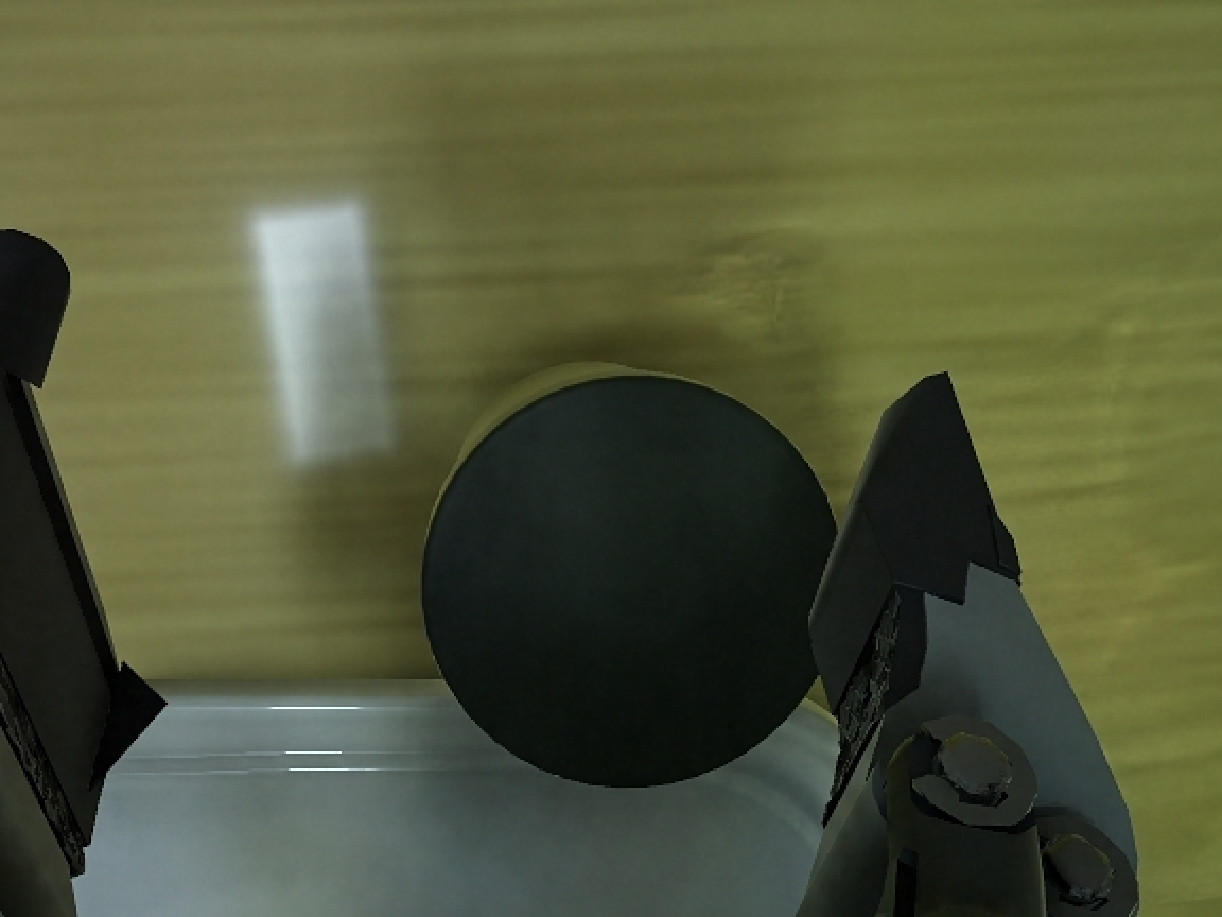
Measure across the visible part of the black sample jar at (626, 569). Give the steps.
True size ≈ 6.2 cm
Opposite edges: (597, 784), (653, 371)
Size in pixels = √((653 - 597)² + (784 - 371)²) = 417 px
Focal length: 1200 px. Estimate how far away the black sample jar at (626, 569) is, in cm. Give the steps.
Depth = focal length × true size / size in pixels = 1200 × 6.2 / 417 = 17.8 cm
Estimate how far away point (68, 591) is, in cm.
11.6
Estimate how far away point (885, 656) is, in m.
0.106
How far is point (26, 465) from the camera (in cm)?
10.4
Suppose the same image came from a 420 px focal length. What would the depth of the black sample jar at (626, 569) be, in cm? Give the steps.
Depth = focal length × true size / size in pixels = 420 × 6.2 / 417 = 6.2 cm
